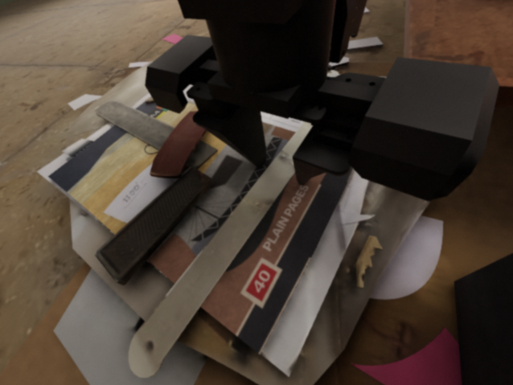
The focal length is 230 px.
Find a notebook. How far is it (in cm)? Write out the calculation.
Pixel: (256, 291)
Endpoints: (252, 232), (308, 262)
Apparent size = sqrt((308 - 252)^2 + (262 - 232)^2) = 64 px
True size: about 4.4 cm
Distance from the camera = focal length * true size / apparent size = 230 * 4.4 / 64 = 15.8 cm
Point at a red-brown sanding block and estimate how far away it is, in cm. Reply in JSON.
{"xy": [178, 147], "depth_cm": 22.9}
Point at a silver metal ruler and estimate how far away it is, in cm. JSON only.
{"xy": [153, 343], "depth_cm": 13.8}
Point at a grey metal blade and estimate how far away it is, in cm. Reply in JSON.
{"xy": [135, 122], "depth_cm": 29.3}
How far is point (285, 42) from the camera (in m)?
0.088
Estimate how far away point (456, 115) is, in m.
0.082
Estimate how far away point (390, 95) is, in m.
0.094
